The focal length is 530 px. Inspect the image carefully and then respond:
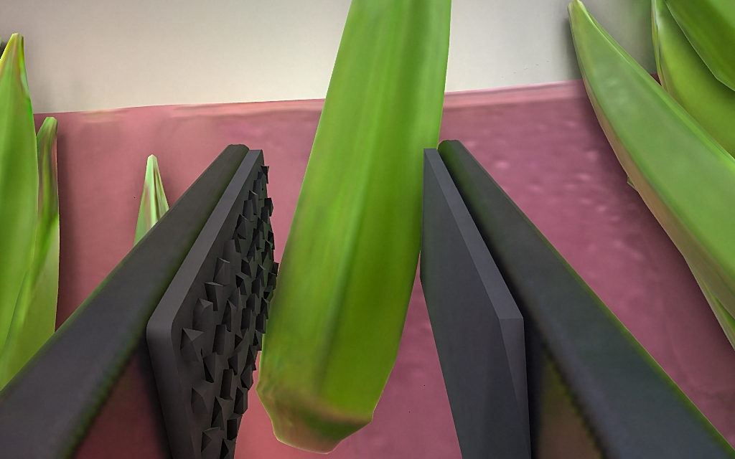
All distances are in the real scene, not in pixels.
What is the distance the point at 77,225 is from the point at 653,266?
178 millimetres

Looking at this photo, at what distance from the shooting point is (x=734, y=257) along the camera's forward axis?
0.395 feet

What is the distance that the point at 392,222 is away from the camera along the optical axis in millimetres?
90

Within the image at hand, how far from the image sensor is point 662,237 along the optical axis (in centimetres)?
15.7

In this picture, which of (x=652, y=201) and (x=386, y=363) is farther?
(x=652, y=201)

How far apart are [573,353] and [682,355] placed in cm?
13.3

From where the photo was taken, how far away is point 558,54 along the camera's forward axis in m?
0.18

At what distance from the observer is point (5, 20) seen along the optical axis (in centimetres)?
20.4

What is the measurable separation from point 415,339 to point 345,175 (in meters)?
0.08

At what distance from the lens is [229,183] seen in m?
0.07

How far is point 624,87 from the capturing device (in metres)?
0.15

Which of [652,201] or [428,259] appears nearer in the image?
[428,259]

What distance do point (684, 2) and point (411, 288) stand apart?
12.6cm

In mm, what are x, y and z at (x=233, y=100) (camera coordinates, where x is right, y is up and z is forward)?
(-47, 45, 185)

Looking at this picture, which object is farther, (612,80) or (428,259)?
(612,80)

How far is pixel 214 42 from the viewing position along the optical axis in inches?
7.63

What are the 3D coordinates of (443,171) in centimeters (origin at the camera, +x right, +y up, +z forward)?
(1.1, 0.8, 7.6)
